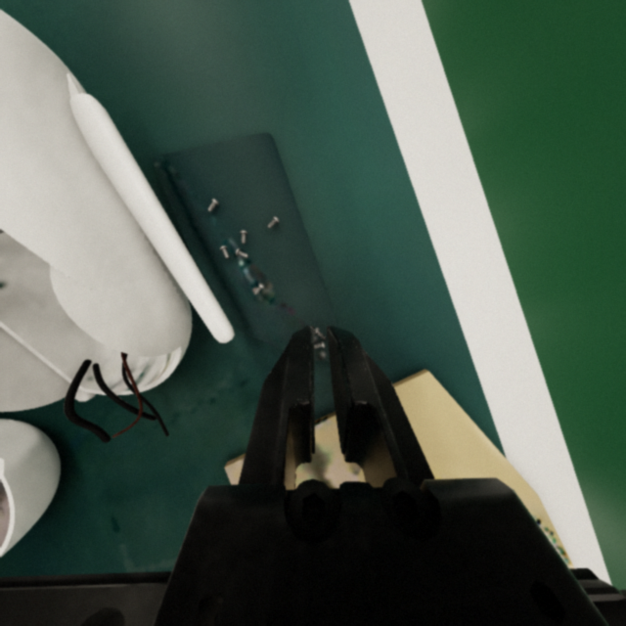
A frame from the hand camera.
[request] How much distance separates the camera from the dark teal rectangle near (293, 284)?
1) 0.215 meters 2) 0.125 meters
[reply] 2) 0.125 meters
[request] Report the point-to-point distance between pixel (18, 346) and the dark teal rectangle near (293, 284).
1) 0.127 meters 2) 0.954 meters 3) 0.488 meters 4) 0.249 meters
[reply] 1) 0.127 meters
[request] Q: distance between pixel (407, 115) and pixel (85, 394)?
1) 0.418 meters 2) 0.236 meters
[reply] 2) 0.236 meters
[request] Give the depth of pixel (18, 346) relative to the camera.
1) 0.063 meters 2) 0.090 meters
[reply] 2) 0.090 meters
